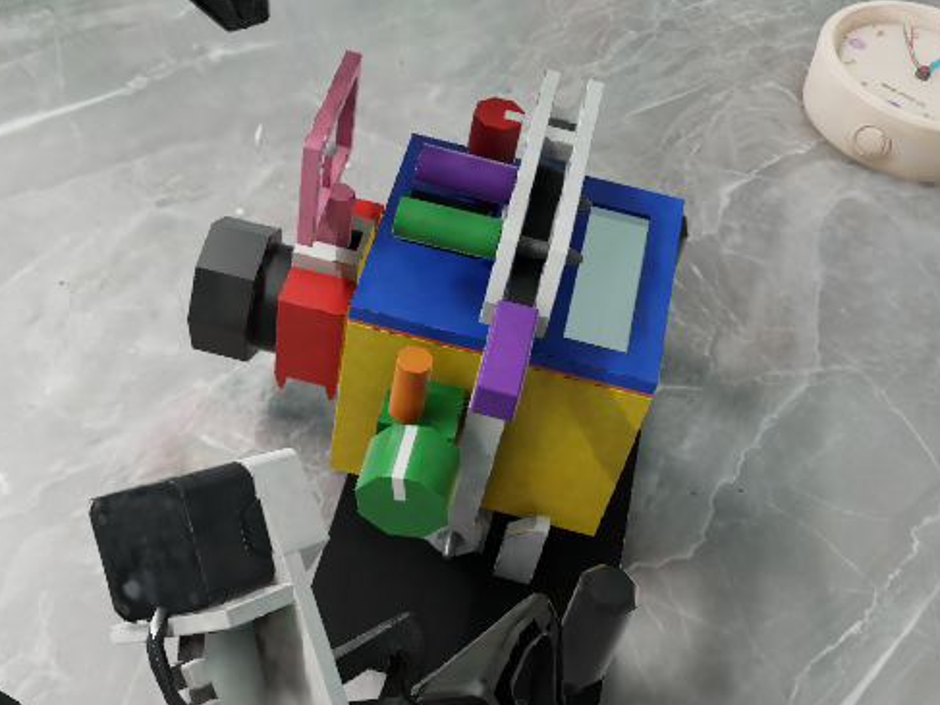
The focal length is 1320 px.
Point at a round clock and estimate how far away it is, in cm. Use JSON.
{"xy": [859, 95], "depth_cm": 72.9}
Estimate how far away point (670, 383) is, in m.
0.633
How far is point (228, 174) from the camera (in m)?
0.687
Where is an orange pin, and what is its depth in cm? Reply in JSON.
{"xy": [402, 389], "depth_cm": 45.1}
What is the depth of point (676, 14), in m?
0.826
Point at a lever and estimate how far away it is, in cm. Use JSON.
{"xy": [491, 379], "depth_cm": 39.8}
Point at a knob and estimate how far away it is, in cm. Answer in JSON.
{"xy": [417, 485], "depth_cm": 44.5}
